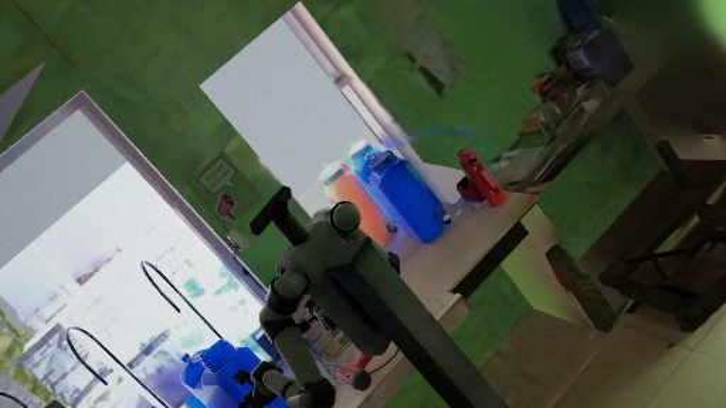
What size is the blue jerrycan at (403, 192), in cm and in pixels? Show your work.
Physical size ≈ 44.5 cm
Endpoints: (372, 154), (439, 236)
Size in the image = √((439 − 372)² + (236 − 154)²) = 106 px
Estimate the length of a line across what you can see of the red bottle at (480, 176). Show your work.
Physical size ≈ 27.4 cm
Endpoints: (461, 150), (500, 203)
Size in the image = √((500 − 461)² + (203 − 150)²) = 66 px
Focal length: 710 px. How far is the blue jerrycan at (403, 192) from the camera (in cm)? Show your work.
Depth = focal length × physical size ÷ size in the image = 710 × 44.5 ÷ 106 = 298.1 cm
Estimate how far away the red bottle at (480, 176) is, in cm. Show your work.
Depth = focal length × physical size ÷ size in the image = 710 × 27.4 ÷ 66 = 294.8 cm
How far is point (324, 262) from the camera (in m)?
2.012
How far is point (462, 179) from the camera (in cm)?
306.5
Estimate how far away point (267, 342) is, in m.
3.001
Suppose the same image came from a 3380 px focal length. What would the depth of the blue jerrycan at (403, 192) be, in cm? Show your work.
Depth = focal length × physical size ÷ size in the image = 3380 × 44.5 ÷ 106 = 1419.0 cm
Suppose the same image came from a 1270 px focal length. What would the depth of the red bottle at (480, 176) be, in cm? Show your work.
Depth = focal length × physical size ÷ size in the image = 1270 × 27.4 ÷ 66 = 527.2 cm
